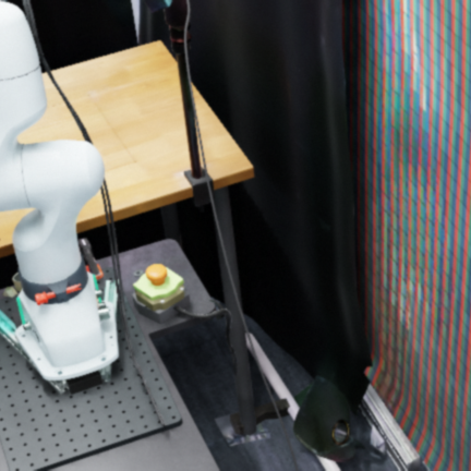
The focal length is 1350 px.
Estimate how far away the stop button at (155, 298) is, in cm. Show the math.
Actual size ≈ 10.5 cm
Endpoints: (140, 314), (179, 275)
Apparent size = sqrt((179 - 140)^2 + (314 - 275)^2) = 55 px
Distance from the camera = focal length * actual size / apparent size = 1350 * 10.5 / 55 = 257.7 cm
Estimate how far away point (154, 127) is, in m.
3.048
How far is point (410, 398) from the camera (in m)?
3.150
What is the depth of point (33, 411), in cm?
239.2
